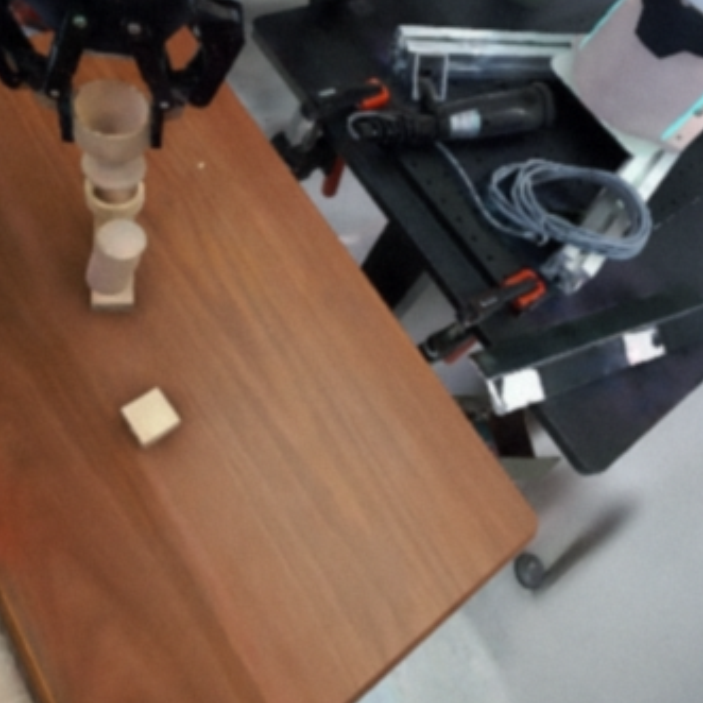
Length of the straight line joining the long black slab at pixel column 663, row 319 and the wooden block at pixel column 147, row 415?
0.515 meters
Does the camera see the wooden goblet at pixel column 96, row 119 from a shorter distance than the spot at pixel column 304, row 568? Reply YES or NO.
YES
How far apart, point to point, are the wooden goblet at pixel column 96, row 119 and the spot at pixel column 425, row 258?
0.338 meters
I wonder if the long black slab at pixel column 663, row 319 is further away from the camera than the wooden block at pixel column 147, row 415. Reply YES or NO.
YES
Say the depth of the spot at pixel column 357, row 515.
0.458 meters
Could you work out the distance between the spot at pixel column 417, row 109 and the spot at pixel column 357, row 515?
0.446 meters
